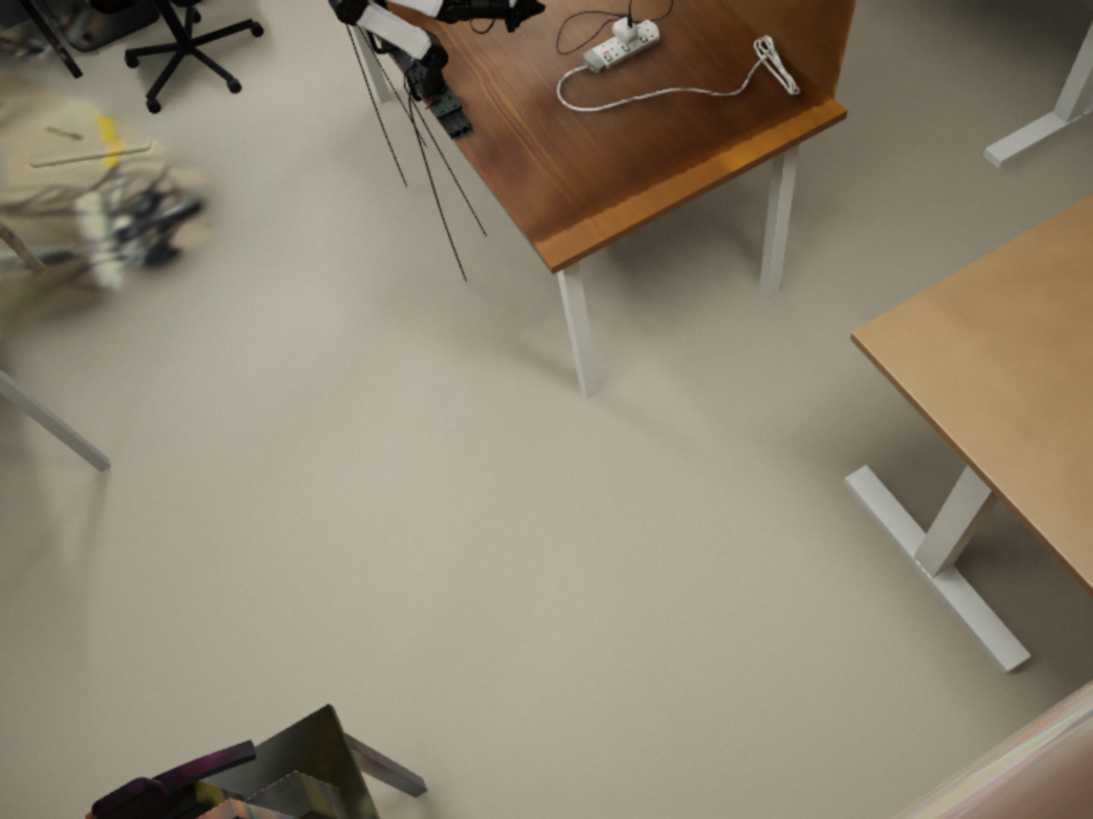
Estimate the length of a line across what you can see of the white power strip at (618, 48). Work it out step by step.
True span: about 20.8 cm
Endpoints: (587, 65), (657, 28)
Span in pixels = sqrt((657 - 587)^2 + (65 - 28)^2) = 79 px
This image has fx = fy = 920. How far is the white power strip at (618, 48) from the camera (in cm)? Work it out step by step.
Depth = focal length * true span / span in pixels = 920 * 20.8 / 79 = 242.2 cm
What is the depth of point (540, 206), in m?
2.144
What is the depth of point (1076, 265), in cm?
189.4
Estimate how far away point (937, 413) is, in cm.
177.3
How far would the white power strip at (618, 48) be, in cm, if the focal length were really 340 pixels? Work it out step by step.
Depth = focal length * true span / span in pixels = 340 * 20.8 / 79 = 89.5 cm
